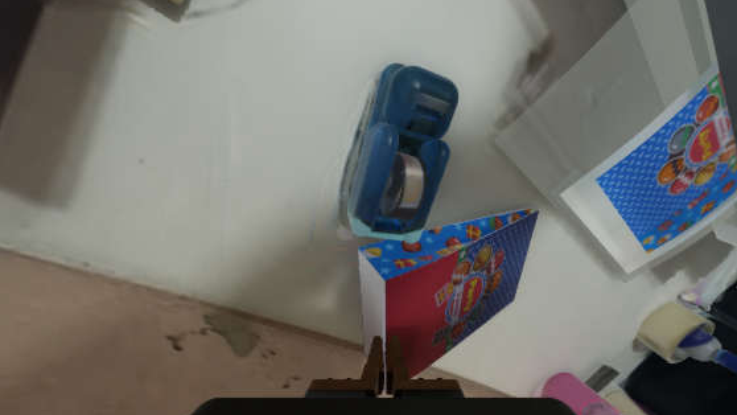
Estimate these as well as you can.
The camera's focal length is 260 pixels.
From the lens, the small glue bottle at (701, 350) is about 36 cm away.
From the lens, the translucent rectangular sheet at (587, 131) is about 21 cm away.
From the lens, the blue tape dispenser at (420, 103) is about 15 cm away.
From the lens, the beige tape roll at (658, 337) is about 40 cm away.
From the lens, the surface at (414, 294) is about 19 cm away.
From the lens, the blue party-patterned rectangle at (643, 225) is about 27 cm away.
